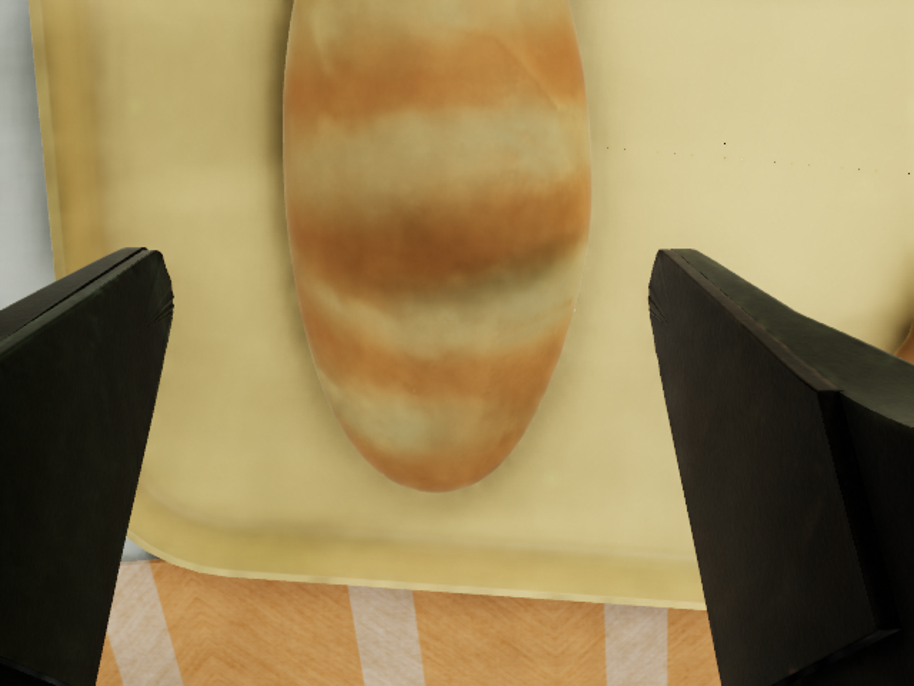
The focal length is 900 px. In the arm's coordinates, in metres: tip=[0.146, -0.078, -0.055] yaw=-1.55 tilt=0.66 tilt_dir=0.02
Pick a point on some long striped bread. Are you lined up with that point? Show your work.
Long striped bread: at (469, 209)
Where the gripper would land if it went straight down: (419, 197)
Offset right in the image ≈ 0.009 m
Offset up in the image ≈ -0.002 m
Image right, in the arm's axes = (cos(yaw), sin(yaw)) = (cos(-1.55), sin(-1.55)) = (0.021, -1.000)
Image up, in the arm's axes = (-sin(yaw), cos(yaw)) = (1.000, 0.021)
Move = offset right · image right + offset up · image up = 0.009 · (0.021, -1.000) + (-0.002) · (1.000, 0.021) = (-0.002, -0.009) m
Target = tip + move = (0.146, -0.078) + (-0.002, -0.009) = (0.144, -0.087) m
Distance to move = √((-0.002)² + (-0.009)²) = 0.009 m
Lined up (within 0.02 m)? 0.009 < 0.02, so yes
